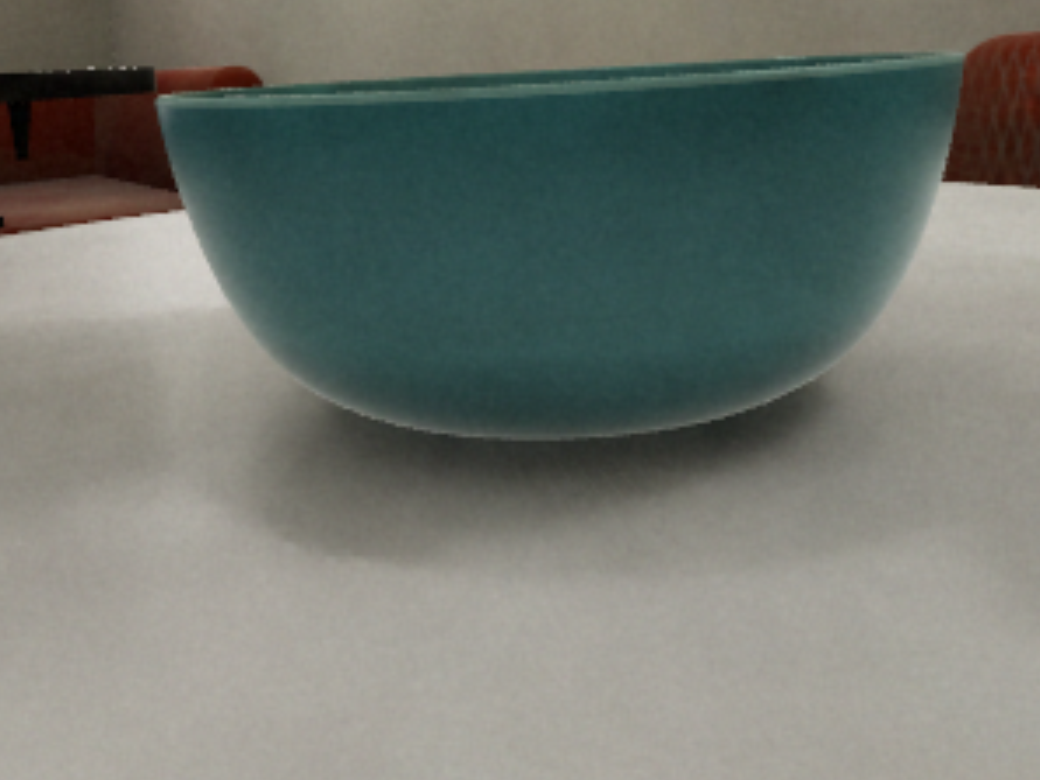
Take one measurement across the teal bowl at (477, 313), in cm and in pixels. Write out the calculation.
Physical size ≈ 13.1 cm
Edge pixels: (213, 272), (923, 234)
Size in the image = √((923 - 213)² + (272 - 234)²) = 711 px
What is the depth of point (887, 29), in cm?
131.0
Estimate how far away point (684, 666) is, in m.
0.137
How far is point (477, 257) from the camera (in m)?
0.179
